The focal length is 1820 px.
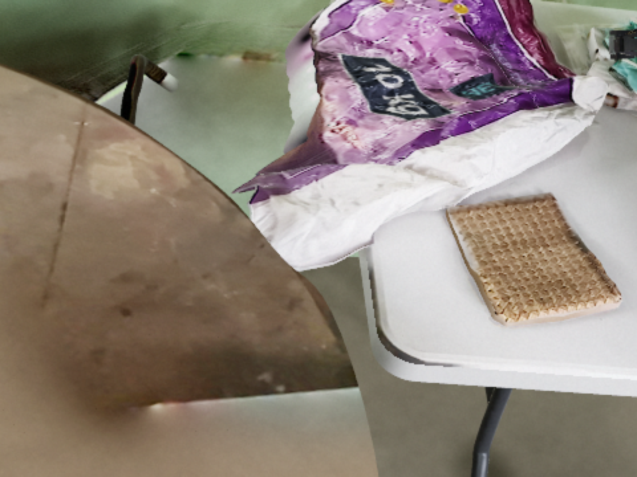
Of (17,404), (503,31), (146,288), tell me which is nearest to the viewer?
(17,404)

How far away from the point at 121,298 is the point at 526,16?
0.83 m

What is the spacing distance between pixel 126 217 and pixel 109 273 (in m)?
0.09

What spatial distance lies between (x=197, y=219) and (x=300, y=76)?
472 mm

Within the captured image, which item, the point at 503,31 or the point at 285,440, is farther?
the point at 503,31

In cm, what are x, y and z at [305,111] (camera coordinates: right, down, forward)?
(-1.7, -17.2, 247.5)

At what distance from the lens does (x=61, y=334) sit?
1.96 metres

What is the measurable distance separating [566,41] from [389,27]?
279mm

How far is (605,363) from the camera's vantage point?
86.95 inches

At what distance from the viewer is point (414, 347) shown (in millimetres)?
2167

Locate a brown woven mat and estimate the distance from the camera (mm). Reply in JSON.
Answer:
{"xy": [552, 276], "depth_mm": 2285}

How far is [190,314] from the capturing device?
6.610 ft

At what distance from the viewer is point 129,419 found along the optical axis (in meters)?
1.90

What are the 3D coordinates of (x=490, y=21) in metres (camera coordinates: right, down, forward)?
(0.239, -0.301, 2.529)

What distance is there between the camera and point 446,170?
2.33m

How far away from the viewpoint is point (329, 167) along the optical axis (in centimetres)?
232.7

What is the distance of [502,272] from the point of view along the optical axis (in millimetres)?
2271

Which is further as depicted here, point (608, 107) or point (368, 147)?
point (608, 107)
